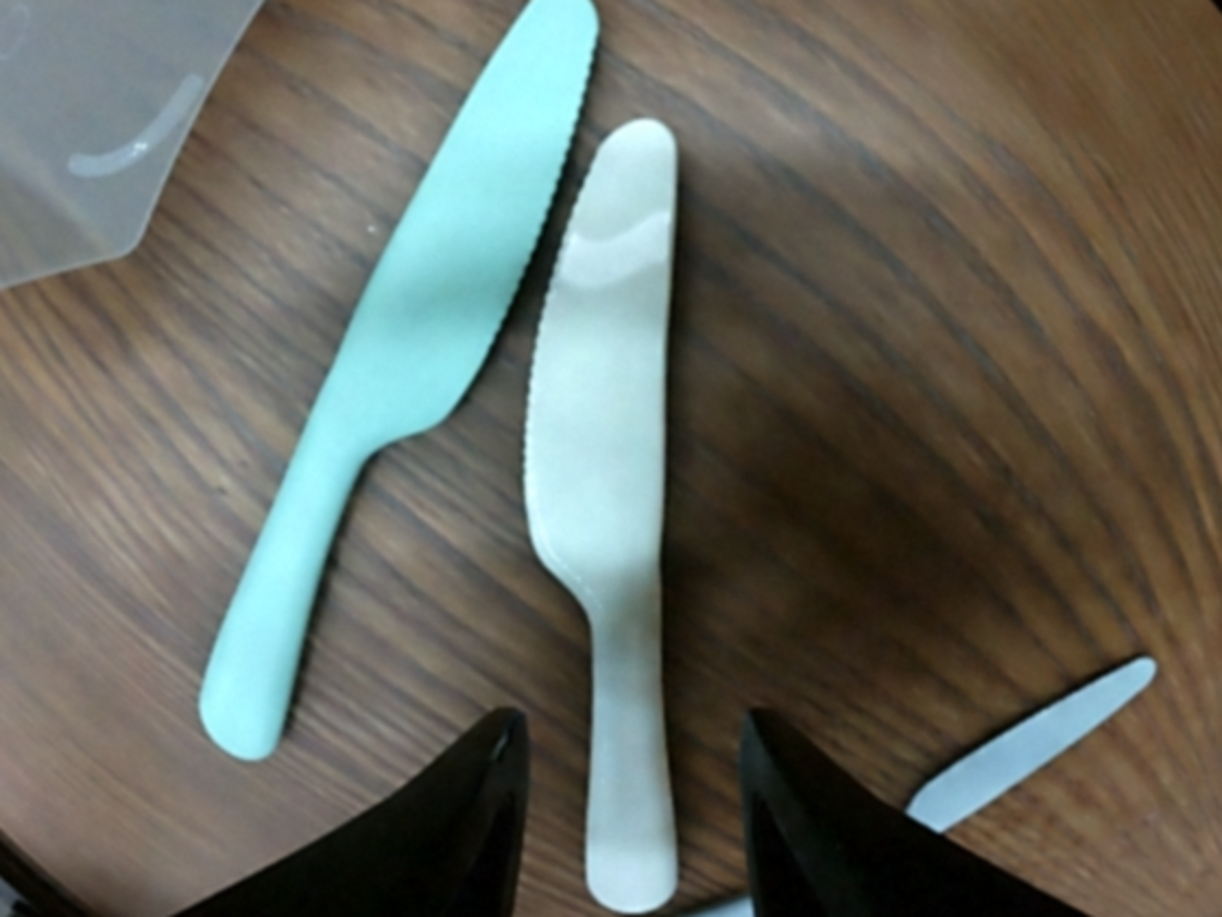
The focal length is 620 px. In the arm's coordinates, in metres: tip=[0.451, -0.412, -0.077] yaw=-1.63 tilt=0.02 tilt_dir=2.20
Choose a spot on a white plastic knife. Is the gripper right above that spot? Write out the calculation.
White plastic knife: at (607, 304)
Going straight down, the gripper lands at: (633, 686)
Error right in the picture ≈ -0.004 m
Error up in the picture ≈ 0.065 m
Picture right, in the arm's axes = (cos(yaw), sin(yaw)) = (cos(-1.63), sin(-1.63)) = (-0.059, -0.998)
Picture up, in the arm's axes = (-sin(yaw), cos(yaw)) = (0.998, -0.059)
Move = error right × picture right + error up × picture up = -0.004 × (-0.059, -0.998) + 0.065 × (0.998, -0.059) = (0.065, 0.000) m
Target = tip + move = (0.451, -0.412) + (0.065, 0.000) = (0.516, -0.412) m
Distance to move = √(0.065² + 0.000²) = 0.065 m
Lined up (within 0.02 m)? 0.065 ≥ 0.02, so no
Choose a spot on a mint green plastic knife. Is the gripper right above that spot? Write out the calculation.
Mint green plastic knife: at (505, 188)
Going straight down, the gripper lands at: (633, 686)
Error right in the picture ≈ -0.019 m
Error up in the picture ≈ 0.082 m
Picture right, in the arm's axes = (cos(yaw), sin(yaw)) = (cos(-1.63), sin(-1.63)) = (-0.059, -0.998)
Picture up, in the arm's axes = (-sin(yaw), cos(yaw)) = (0.998, -0.059)
Move = error right × picture right + error up × picture up = -0.019 × (-0.059, -0.998) + 0.082 × (0.998, -0.059) = (0.083, 0.014) m
Target = tip + move = (0.451, -0.412) + (0.083, 0.014) = (0.534, -0.398) m
Distance to move = √(0.083² + 0.014²) = 0.084 m
Lined up (within 0.02 m)? 0.084 ≥ 0.02, so no
